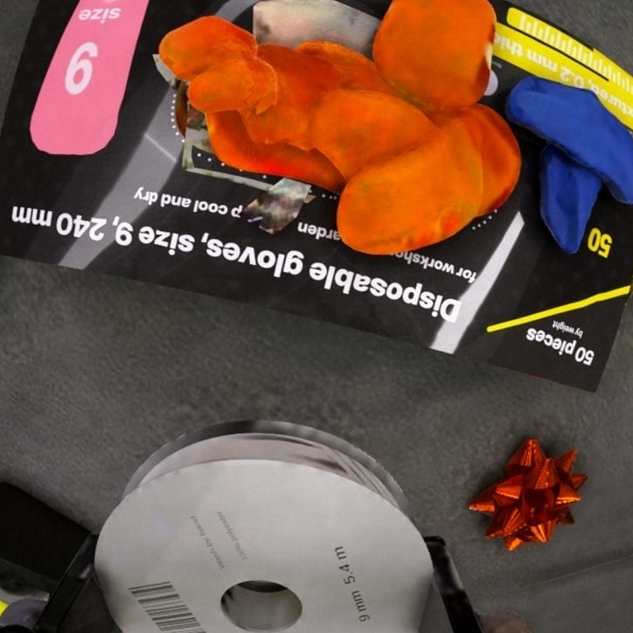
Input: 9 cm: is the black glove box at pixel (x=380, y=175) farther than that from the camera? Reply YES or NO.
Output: YES.
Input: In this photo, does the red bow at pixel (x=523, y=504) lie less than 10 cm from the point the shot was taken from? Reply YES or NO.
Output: NO.
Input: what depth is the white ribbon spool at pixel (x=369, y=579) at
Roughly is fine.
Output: 8 cm.
